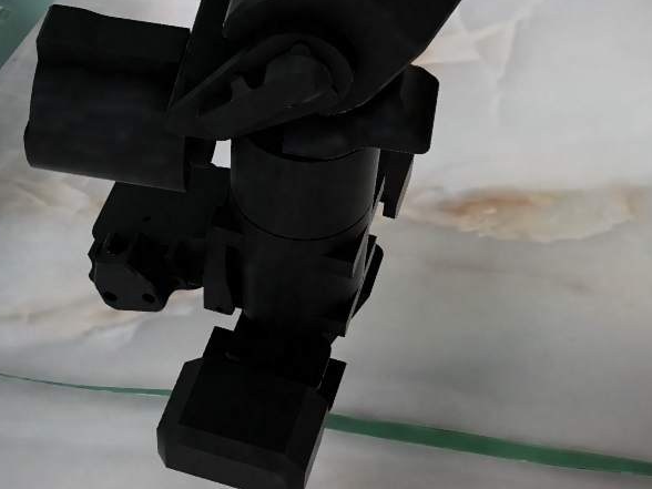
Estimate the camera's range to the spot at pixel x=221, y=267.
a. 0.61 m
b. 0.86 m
a. 0.61 m
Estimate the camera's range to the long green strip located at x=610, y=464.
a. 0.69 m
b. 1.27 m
a. 0.69 m
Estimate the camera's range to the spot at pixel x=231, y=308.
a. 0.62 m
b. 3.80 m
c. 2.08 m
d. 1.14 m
a. 0.62 m
